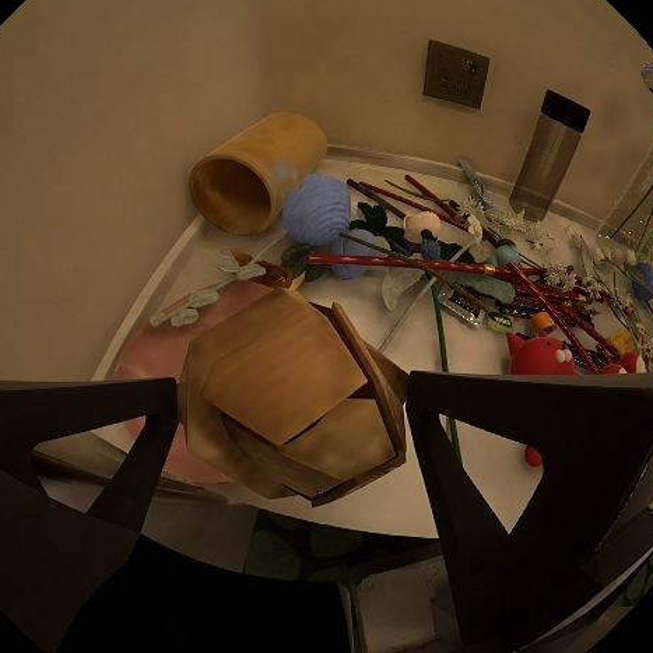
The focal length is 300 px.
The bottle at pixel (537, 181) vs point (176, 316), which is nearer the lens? Point (176, 316)
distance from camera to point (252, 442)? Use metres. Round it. 0.06 m
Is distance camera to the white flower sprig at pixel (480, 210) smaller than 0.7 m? Yep
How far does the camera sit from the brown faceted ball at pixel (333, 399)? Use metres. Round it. 0.06 m
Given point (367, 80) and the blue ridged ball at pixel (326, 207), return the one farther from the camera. Point (367, 80)
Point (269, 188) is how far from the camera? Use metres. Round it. 0.24 m
